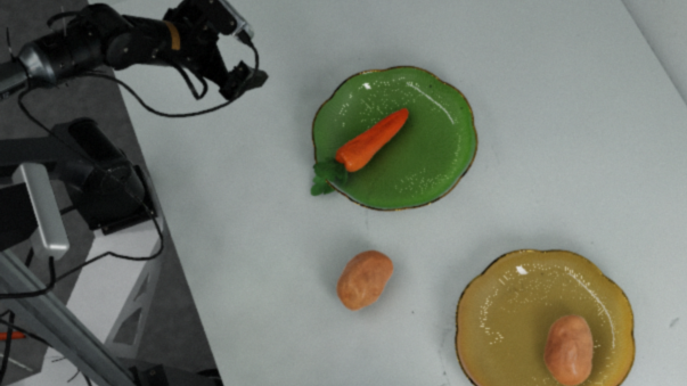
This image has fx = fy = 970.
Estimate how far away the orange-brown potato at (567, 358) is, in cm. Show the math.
True size: about 9.4 cm
Endpoints: (565, 384), (571, 314)
Size in pixels = sqrt((571 - 565)^2 + (384 - 314)^2) = 70 px
Distance = focal length * true size / size in pixels = 970 * 9.4 / 70 = 130.3 cm
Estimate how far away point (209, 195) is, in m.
1.445
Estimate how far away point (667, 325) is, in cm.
136.2
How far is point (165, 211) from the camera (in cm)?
143.4
